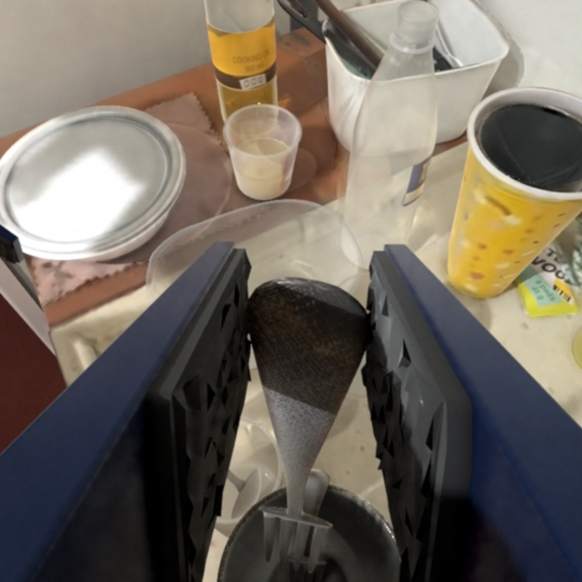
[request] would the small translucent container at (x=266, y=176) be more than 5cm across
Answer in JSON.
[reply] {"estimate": true}
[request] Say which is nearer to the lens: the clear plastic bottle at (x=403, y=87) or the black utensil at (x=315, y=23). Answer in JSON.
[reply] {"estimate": "clear plastic bottle"}
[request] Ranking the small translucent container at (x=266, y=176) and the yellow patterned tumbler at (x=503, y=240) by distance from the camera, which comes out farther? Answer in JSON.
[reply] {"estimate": "small translucent container"}
